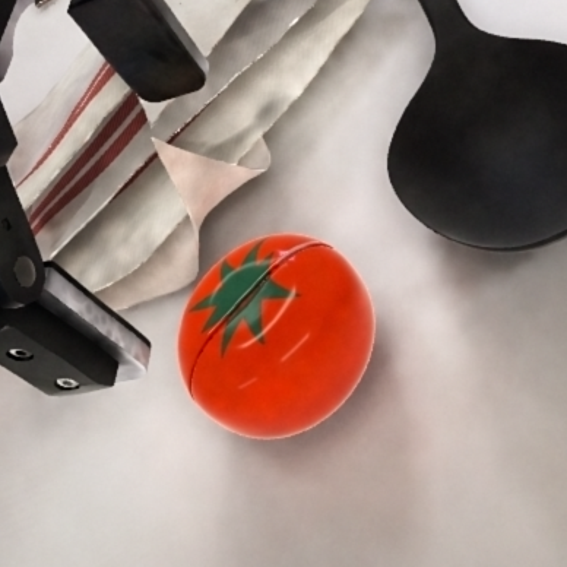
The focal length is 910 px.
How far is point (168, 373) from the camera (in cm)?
31.0
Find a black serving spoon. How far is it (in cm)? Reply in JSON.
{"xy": [522, 157], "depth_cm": 29.8}
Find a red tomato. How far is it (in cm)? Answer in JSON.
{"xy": [288, 374], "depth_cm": 24.4}
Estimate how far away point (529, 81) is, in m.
0.31
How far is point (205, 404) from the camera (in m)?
0.26
